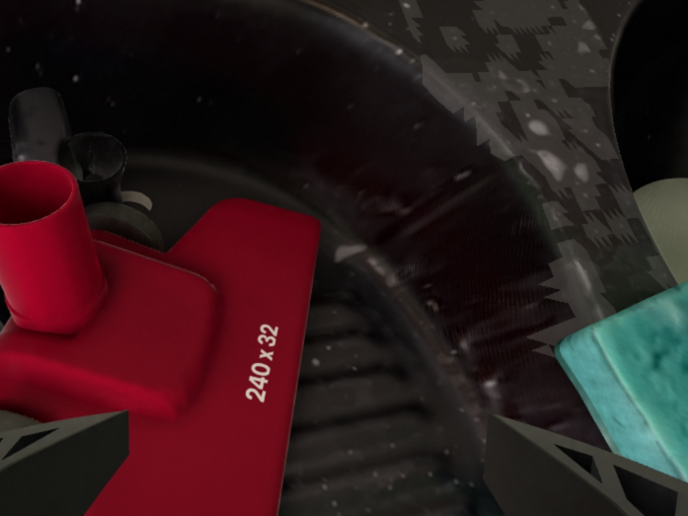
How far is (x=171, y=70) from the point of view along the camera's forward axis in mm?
347

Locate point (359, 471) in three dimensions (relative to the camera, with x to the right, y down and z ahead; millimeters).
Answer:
(7, 105, 268)

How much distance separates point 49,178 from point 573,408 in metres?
0.26

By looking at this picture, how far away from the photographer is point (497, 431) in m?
0.12

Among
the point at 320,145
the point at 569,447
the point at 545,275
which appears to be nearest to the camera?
the point at 569,447

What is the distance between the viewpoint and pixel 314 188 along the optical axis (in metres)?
0.38

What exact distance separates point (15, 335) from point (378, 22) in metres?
0.26

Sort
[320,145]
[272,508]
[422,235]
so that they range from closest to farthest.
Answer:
[272,508]
[422,235]
[320,145]

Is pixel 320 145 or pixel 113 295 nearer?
pixel 113 295

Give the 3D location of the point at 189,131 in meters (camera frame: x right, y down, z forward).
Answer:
(-0.111, -0.090, 0.374)

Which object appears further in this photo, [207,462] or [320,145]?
[320,145]

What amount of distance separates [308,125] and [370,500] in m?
0.23

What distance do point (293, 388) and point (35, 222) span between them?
5.52 inches

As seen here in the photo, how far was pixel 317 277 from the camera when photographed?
35.2cm

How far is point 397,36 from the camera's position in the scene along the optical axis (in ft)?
1.05

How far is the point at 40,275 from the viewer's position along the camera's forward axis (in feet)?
0.67

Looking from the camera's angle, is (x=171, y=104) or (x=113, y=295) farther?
(x=171, y=104)

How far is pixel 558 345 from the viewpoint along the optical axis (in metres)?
0.25

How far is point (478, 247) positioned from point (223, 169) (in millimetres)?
187

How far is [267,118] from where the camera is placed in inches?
14.38

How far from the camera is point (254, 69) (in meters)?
0.35

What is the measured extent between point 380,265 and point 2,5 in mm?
276

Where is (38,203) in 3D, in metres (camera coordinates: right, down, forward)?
(-0.133, -0.024, 0.224)
